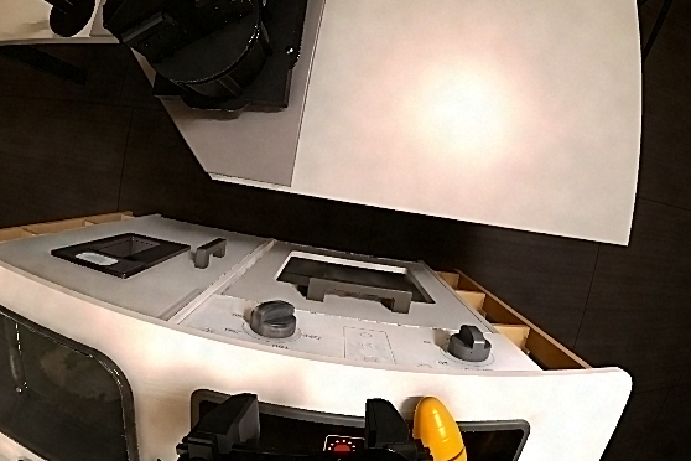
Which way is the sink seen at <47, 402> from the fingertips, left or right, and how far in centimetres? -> Left: 33.9 cm.
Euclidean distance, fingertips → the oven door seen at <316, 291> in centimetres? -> 25.6 cm.
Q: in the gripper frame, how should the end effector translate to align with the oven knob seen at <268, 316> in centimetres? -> Left: 4.7 cm, up: 1.9 cm.
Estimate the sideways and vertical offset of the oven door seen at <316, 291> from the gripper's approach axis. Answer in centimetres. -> Left: 1.5 cm, up: 2.1 cm.
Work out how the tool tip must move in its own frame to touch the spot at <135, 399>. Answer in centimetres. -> Left: 15.5 cm, down: 5.4 cm, forward: 9.2 cm.
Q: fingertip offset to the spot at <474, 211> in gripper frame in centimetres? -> Right: 14.9 cm, up: 10.9 cm, forward: 19.9 cm.
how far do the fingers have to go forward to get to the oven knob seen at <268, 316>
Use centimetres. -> 13.7 cm.
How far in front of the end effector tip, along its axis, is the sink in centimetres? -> 15.8 cm.
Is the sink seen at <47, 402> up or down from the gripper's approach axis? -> Down.
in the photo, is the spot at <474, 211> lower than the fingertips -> No.
